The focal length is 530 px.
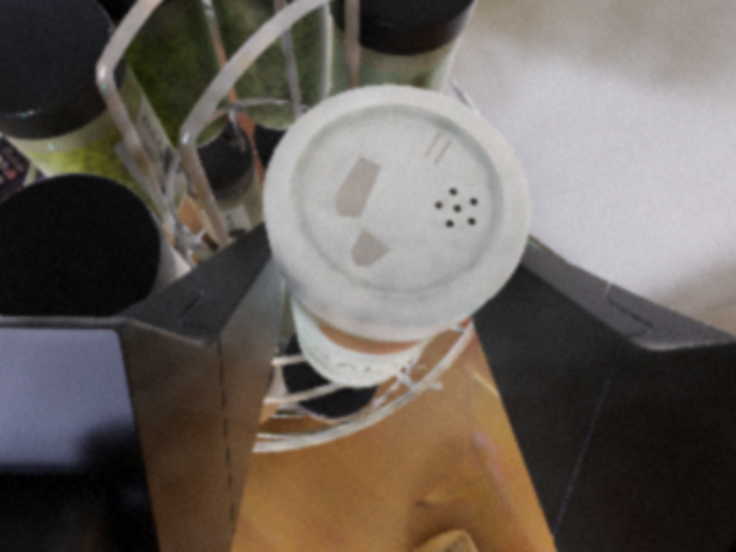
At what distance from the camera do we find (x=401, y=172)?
0.083 m

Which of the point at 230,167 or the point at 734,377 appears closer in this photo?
the point at 734,377

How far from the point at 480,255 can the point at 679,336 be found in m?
0.026

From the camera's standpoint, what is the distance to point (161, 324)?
0.201 ft

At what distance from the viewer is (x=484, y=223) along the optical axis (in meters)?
0.081

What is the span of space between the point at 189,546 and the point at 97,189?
9.0 centimetres

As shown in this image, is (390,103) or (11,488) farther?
(390,103)

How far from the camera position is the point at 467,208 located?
8.2cm

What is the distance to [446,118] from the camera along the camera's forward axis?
85 mm

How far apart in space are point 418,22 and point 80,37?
0.091 metres

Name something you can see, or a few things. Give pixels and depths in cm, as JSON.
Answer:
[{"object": "white salt shaker", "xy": [390, 257], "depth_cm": 7.8}]

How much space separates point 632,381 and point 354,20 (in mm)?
106

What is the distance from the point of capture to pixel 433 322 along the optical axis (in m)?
0.075

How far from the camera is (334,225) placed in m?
0.079

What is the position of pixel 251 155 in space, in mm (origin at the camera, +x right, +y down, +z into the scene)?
(-62, -67, 263)

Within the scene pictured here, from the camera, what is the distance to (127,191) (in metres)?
0.119

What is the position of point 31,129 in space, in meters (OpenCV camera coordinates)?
(-0.089, -0.040, 0.128)
